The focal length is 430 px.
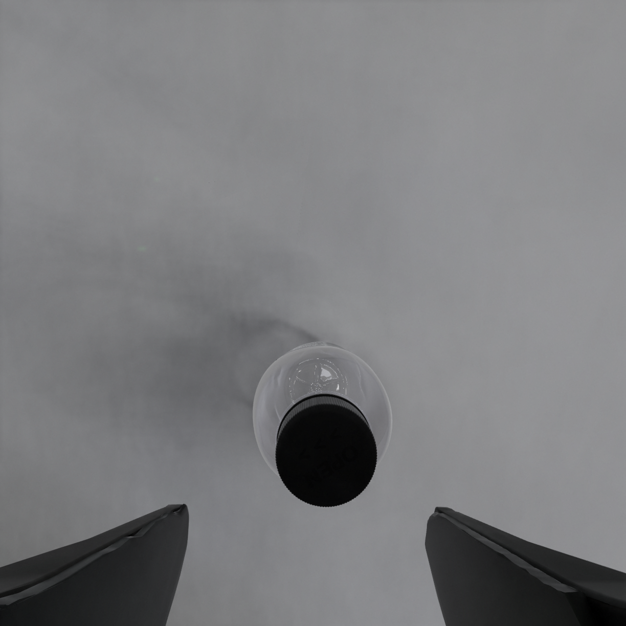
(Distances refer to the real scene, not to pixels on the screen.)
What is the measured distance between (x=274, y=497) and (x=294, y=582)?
5.5cm

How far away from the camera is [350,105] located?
0.949ft

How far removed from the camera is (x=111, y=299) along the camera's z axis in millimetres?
282

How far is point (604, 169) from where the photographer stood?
0.29 m

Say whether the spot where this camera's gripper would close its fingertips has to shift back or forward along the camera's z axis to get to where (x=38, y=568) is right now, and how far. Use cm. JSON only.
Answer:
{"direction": "back", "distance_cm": 5.0}

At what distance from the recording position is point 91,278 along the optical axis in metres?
0.28

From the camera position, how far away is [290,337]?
0.28 metres

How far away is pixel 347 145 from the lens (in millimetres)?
288

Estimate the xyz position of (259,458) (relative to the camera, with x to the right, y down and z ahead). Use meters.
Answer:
(-0.035, 0.094, 0.279)

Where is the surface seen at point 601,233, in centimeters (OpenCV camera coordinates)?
(19.4, -5.3, 28.7)

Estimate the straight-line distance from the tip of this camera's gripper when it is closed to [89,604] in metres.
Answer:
0.06

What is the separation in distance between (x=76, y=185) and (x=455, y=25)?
27.9 centimetres

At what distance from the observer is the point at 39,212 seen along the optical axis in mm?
284

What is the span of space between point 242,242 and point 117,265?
84mm

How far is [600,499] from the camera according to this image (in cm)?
28.0

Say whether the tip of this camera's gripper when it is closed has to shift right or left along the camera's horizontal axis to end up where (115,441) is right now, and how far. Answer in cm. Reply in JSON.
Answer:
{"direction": "left", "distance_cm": 12.7}

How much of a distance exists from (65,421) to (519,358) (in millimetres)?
301

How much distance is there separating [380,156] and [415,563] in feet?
0.88

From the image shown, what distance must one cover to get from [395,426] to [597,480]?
0.14 m

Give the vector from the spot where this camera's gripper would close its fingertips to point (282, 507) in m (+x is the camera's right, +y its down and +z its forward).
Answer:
(-0.018, 0.078, 0.165)

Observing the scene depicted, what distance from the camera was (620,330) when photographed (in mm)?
284

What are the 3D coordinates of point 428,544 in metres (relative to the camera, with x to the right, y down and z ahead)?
(0.030, 0.061, 0.112)
